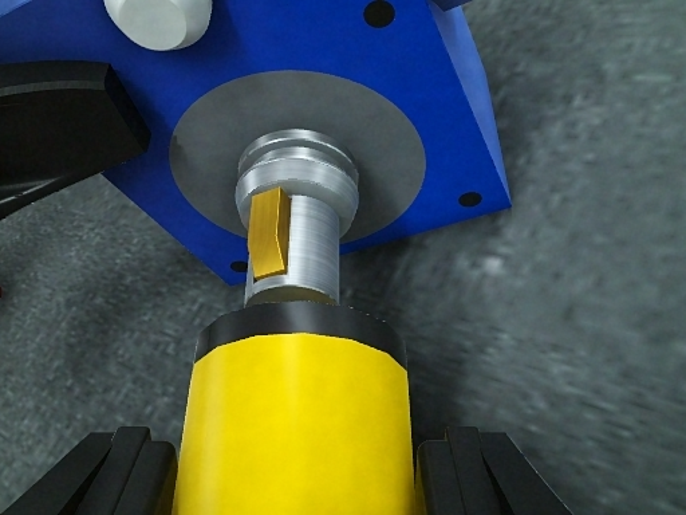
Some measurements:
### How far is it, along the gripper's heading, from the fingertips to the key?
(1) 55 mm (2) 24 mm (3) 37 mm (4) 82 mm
2

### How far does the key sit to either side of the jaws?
Left: 6 mm

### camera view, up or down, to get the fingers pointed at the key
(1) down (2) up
2

